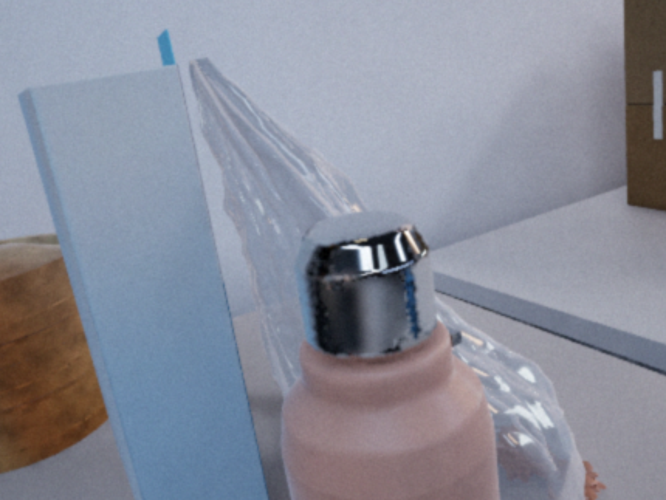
Input: Find how much deeper the surface at x=521, y=104 is than the pink flask @ x=384, y=480 in this image. Reply in plain English.
Output: That's about 67.0 centimetres.
Input: Find how much deeper the surface at x=609, y=132 is than the surface at x=336, y=109 in this image. Reply in plain English.
Output: That's about 23.9 centimetres.
Input: Find how much deeper the surface at x=293, y=58 is than the surface at x=92, y=109 in this image. Reply in plain English.
Output: That's about 43.7 centimetres.
Input: Is the surface at x=237, y=67 out past 30 centimetres from the camera?
Output: yes
Input: depth of the surface at x=112, y=62
Reply in plain English.
Output: 61.2 centimetres.
Input: I need the actual distance from the pink flask @ x=384, y=480 to the surface at x=293, y=58, not the on-screen one. Reply in plain English.
Output: roughly 57.6 centimetres
